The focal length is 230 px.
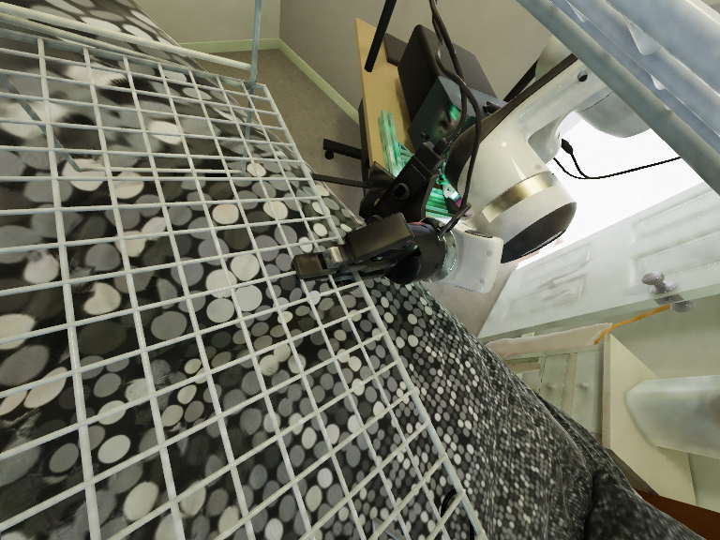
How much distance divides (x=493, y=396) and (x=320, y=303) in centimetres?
40.7

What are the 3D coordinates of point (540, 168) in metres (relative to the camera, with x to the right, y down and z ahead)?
(0.209, -0.118, 0.266)

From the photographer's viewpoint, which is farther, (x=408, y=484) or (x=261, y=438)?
(x=408, y=484)

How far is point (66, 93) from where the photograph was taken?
0.40 meters

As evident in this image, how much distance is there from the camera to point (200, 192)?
0.20 m

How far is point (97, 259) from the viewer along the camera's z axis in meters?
0.32

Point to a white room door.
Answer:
(565, 292)

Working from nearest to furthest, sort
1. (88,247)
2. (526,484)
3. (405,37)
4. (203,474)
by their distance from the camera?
(203,474) < (88,247) < (526,484) < (405,37)

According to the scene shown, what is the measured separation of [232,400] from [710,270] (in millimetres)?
1345

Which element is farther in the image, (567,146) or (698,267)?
(698,267)

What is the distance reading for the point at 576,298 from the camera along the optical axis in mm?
1079

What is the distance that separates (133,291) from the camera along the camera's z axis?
14.8 cm

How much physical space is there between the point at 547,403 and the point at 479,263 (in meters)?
0.62

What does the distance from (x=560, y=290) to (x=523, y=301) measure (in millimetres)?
207

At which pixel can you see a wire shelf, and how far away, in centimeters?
(398,363), 20.9 centimeters

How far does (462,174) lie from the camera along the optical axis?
1.016 ft

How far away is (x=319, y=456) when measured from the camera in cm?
31.0

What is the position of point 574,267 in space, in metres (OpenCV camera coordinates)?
(1.187, -0.013, 1.274)

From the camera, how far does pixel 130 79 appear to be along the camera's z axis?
220 millimetres
